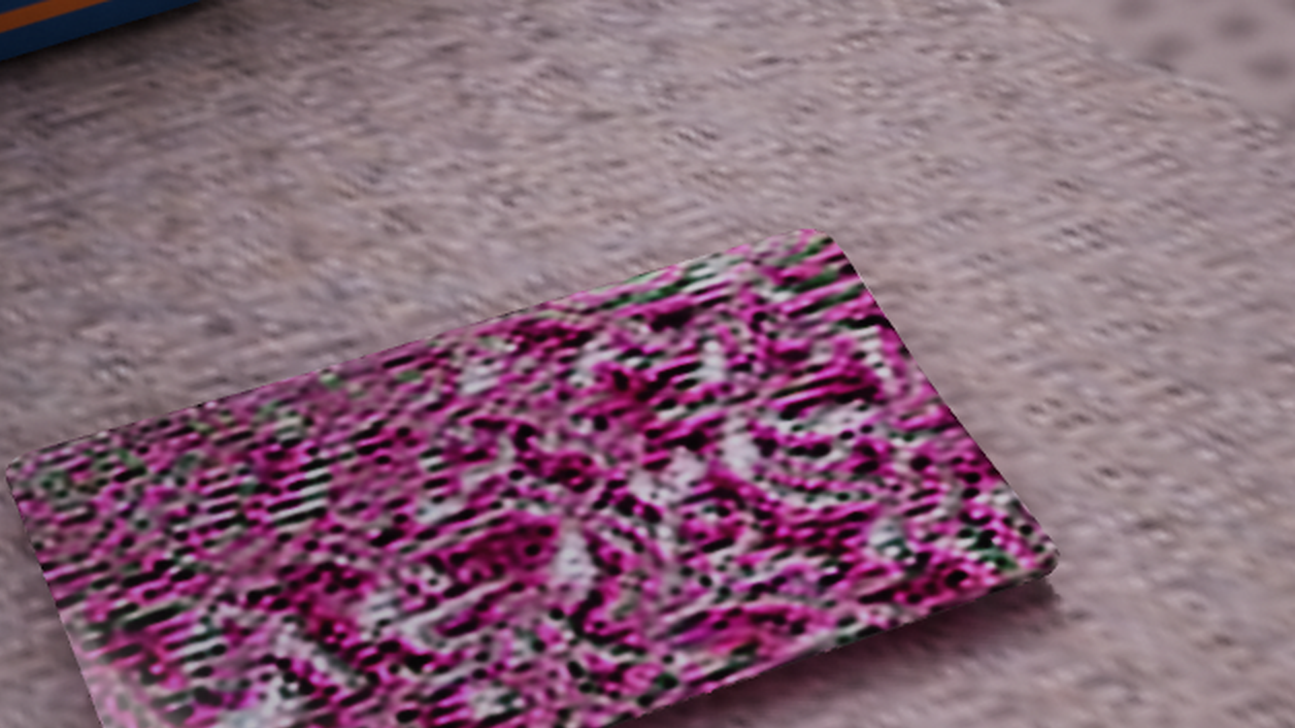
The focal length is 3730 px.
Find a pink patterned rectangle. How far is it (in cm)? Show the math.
Position in the image: (500, 582)
Endpoints: (82, 673), (927, 378)
Size in the image = sqrt((927 - 82)**2 + (673 - 378)**2) = 895 px
Physical size ~ 8.7 cm
Distance from the camera = focal length * physical size / size in the image = 3730 * 8.7 / 895 = 36.3 cm
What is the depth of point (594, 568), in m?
0.347
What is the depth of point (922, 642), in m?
0.343
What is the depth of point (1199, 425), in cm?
36.1
